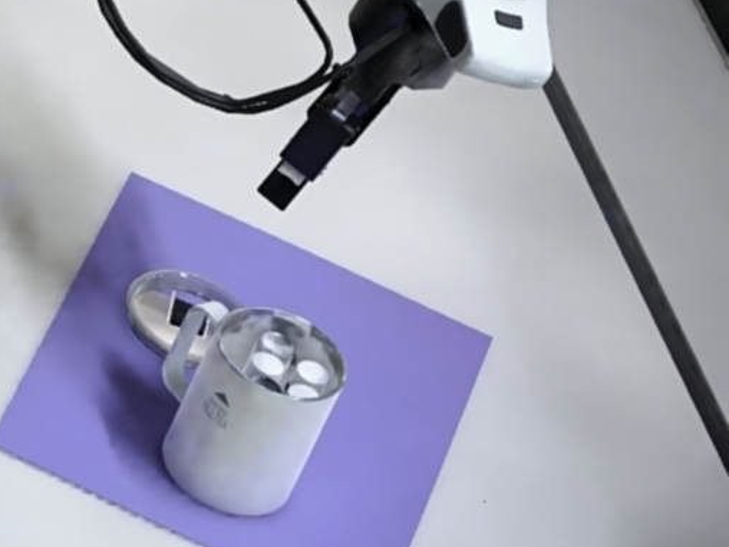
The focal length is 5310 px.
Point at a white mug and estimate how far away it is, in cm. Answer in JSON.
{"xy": [246, 445], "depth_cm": 321.8}
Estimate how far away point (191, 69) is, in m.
3.61
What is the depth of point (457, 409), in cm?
341.1
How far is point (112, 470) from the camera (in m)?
3.25
